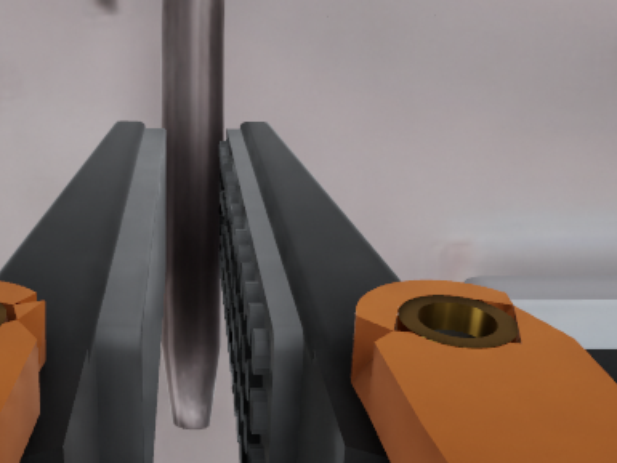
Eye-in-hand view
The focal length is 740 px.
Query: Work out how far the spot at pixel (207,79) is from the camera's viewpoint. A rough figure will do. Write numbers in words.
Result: ten centimetres
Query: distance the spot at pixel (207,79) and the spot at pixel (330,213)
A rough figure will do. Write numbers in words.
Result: four centimetres
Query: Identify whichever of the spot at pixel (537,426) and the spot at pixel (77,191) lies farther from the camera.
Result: the spot at pixel (77,191)
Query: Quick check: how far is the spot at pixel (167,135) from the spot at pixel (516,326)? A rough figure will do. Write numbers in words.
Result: seven centimetres
